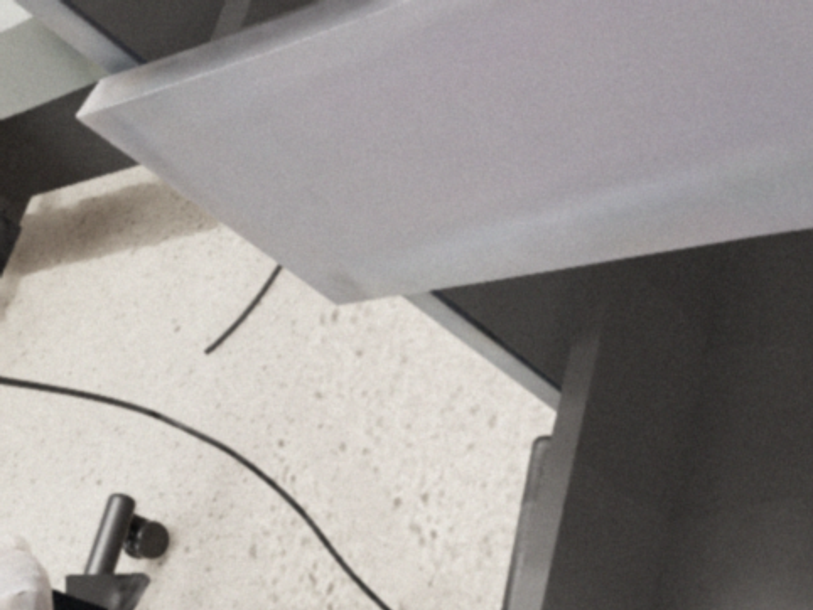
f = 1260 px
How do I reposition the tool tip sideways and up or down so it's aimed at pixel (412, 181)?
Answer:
3.7 centimetres to the left, 1.4 centimetres up
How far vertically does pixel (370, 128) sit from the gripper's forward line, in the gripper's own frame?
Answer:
3.4 centimetres up
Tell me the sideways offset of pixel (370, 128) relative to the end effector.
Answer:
4.8 centimetres to the left
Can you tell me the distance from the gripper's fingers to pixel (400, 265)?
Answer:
~34.2 centimetres
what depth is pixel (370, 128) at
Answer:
~42.7 centimetres
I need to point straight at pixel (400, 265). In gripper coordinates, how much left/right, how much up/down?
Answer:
4.8 centimetres to the left, 2.8 centimetres down
